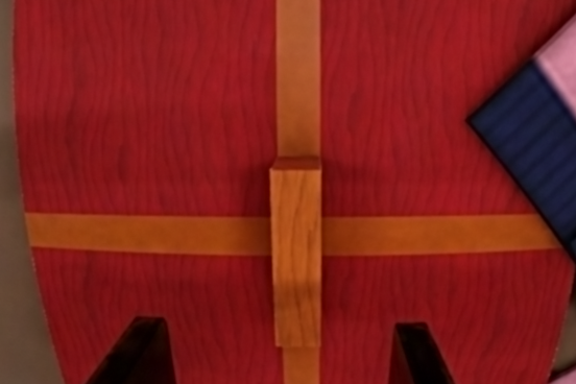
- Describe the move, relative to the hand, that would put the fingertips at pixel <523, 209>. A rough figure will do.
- Right by 8 cm / up by 2 cm / forward by 6 cm.
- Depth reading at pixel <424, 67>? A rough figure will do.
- 14 cm.
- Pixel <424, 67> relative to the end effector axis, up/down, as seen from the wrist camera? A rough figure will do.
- Up by 6 cm.
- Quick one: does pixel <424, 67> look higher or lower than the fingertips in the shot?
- Higher.
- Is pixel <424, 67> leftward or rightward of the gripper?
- Right.
